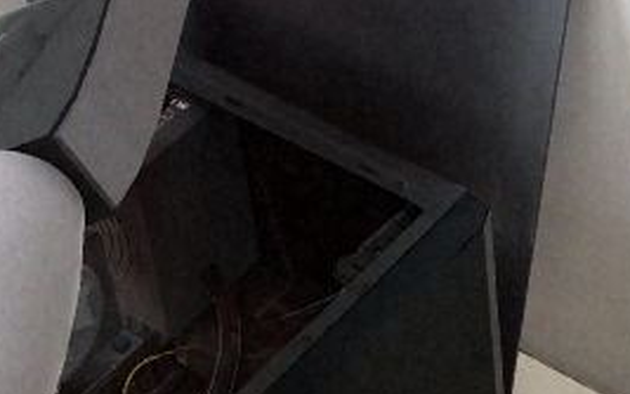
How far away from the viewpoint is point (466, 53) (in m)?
1.620

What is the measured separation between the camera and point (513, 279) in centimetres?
168.4

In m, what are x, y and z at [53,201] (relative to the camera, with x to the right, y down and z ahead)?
(-0.118, 0.002, 1.219)

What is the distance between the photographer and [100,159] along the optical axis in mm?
1248

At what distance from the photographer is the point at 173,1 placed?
134.2 centimetres

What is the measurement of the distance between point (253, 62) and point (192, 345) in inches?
7.50

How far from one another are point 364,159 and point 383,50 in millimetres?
74

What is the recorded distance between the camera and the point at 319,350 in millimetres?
1531

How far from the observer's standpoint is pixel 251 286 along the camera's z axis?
1.808 meters

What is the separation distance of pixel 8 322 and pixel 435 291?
0.463 m

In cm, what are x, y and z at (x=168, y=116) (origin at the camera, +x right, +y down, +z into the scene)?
(-9.2, -5.0, 170.1)

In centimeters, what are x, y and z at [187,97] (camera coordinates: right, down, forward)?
(-8.0, -6.2, 171.1)

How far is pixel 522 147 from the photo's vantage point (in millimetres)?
1624

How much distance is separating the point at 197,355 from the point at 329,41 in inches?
9.04

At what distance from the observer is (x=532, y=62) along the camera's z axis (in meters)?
1.587

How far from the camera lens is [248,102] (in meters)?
1.684
